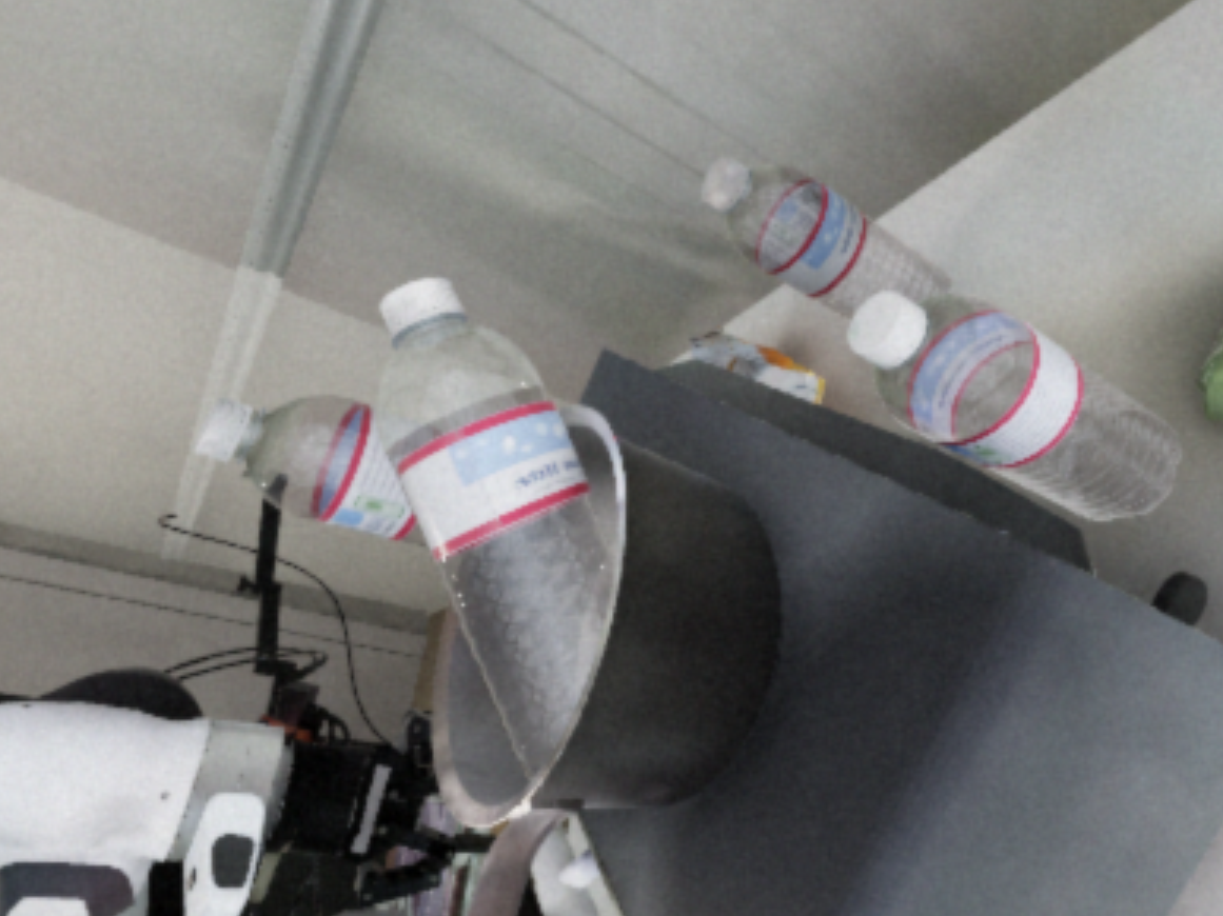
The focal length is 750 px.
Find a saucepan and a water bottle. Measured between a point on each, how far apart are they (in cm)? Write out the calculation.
Saucepan: pixel (668, 645), depth ≈ 23.1 cm
Water bottle: pixel (1095, 431), depth ≈ 32.8 cm
Difference in the image plane ≈ 20.0 cm
Depth difference = 32.8 - 23.1 = 9.7 cm
Straight-line distance = sqrt(difference in the image plane^2 + depth difference^2) = sqrt(20.0^2 + 9.7^2) = 22.2 cm
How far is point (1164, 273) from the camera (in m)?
0.410
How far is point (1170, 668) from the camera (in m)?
0.238
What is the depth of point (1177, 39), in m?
0.449
